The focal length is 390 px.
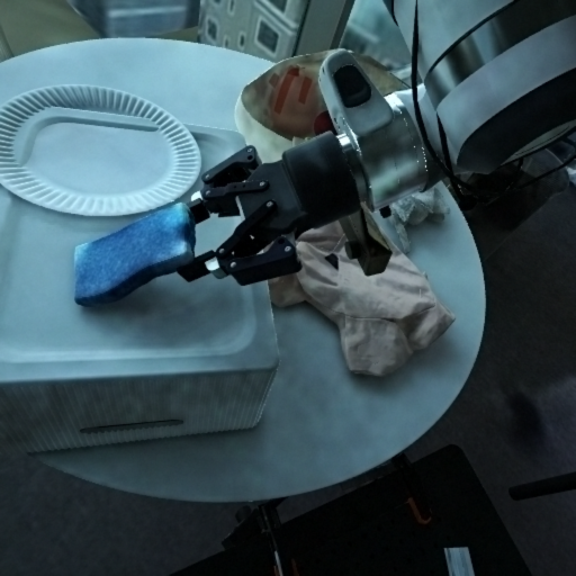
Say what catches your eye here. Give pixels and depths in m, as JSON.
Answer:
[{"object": "white paper plate", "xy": [116, 187], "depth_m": 0.435}, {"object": "blue sponge", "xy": [101, 275], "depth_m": 0.344}]

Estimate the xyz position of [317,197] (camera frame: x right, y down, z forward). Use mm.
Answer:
(24, -74, 322)

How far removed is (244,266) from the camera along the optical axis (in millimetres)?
321

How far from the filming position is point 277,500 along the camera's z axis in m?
0.606

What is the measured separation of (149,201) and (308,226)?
194mm

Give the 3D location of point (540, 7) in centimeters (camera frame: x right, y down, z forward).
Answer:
(13.1, -14.6, 20.5)

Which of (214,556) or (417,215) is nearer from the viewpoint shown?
(214,556)

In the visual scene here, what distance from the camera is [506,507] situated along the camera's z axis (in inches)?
51.72

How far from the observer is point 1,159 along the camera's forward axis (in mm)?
405

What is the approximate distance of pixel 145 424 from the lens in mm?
406

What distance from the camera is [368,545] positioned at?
55.2 cm

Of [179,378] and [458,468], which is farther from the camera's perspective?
[458,468]

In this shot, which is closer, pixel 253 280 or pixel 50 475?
pixel 253 280

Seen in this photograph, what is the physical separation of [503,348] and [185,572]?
5.340ft

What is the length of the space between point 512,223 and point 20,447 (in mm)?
1818

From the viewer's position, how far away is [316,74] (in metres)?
0.800

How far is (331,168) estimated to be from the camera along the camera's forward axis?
1.037ft

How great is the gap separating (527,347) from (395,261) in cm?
142.3
